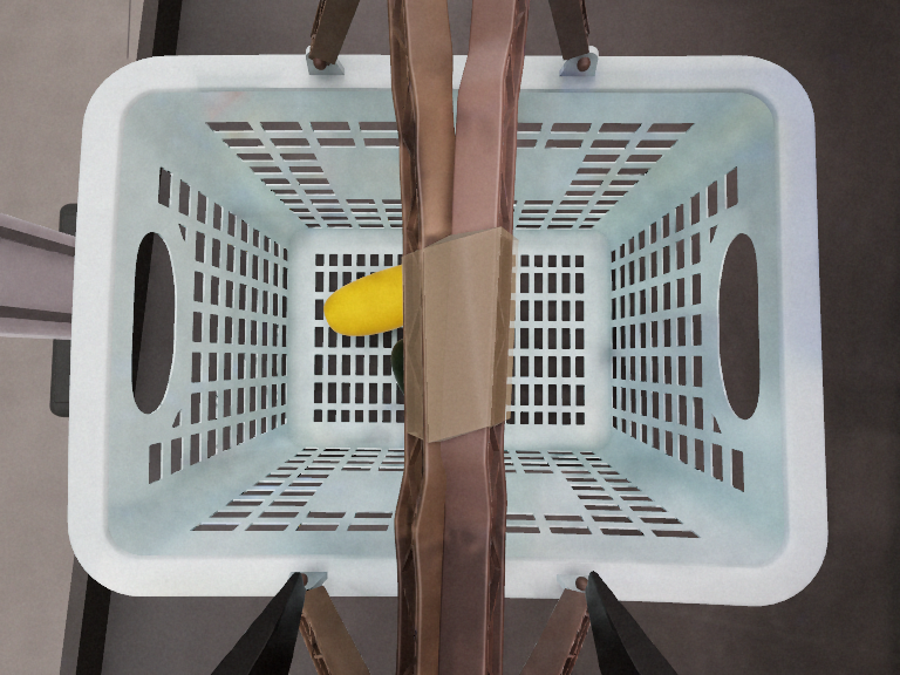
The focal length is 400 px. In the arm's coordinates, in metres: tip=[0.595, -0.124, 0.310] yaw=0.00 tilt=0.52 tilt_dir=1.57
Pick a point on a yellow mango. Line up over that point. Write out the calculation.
Yellow mango: pixel (350, 315)
Where the gripper would land: (447, 426)
Offset right in the picture ≈ -0.087 m
Offset up in the picture ≈ 0.099 m
Picture right, in the arm's axes = (cos(yaw), sin(yaw)) = (cos(0.00), sin(0.00)) = (1.000, 0.000)
Picture up, in the arm's axes = (-sin(yaw), cos(yaw)) = (0.000, 1.000)
Move = offset right · picture right + offset up · picture up = -0.087 · (1.000, 0.000) + 0.099 · (0.000, 1.000) = (-0.087, 0.099) m
Goal = tip + move = (0.595, -0.124) + (-0.087, 0.099) = (0.508, -0.025) m
Length of the move = √((-0.087)² + 0.099²) = 0.132 m
Lined up already (within 0.02 m)? 0.132 ≥ 0.02, so no
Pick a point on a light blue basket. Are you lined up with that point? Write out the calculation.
Light blue basket: pixel (463, 272)
Where the gripper would land: (447, 426)
Offset right in the picture ≈ 0.004 m
Offset up in the picture ≈ 0.082 m
Picture right, in the arm's axes = (cos(yaw), sin(yaw)) = (cos(0.00), sin(0.00)) = (1.000, 0.000)
Picture up, in the arm's axes = (-sin(yaw), cos(yaw)) = (0.000, 1.000)
Move = offset right · picture right + offset up · picture up = 0.004 · (1.000, 0.000) + 0.082 · (0.000, 1.000) = (0.004, 0.082) m
Goal = tip + move = (0.595, -0.124) + (0.004, 0.082) = (0.599, -0.042) m
Length of the move = √(0.004² + 0.082²) = 0.082 m
Lined up (within 0.02 m)? 0.082 ≥ 0.02, so no
